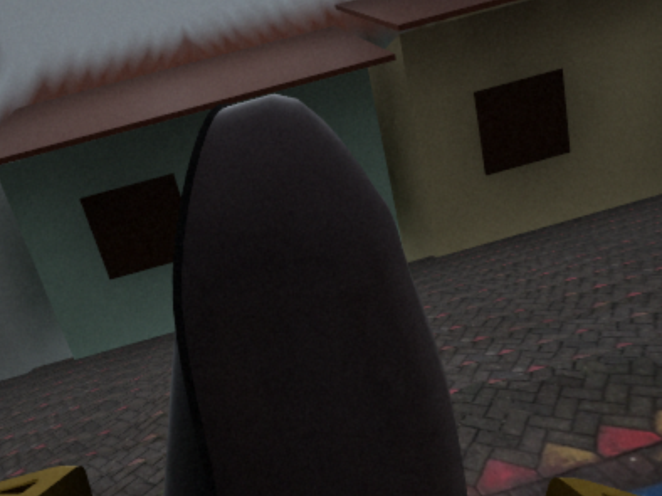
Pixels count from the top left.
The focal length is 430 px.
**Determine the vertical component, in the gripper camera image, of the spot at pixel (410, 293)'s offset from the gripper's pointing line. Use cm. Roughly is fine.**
Roughly 4cm up.

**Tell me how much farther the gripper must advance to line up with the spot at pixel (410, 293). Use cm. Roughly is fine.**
2cm forward.

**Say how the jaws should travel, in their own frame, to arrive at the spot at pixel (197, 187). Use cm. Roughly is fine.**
It's 2cm left, 6cm up and 1cm forward.

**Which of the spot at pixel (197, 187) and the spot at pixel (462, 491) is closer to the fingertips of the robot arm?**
It's the spot at pixel (462, 491).

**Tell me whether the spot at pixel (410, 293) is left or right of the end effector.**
Right, as far as I can tell.

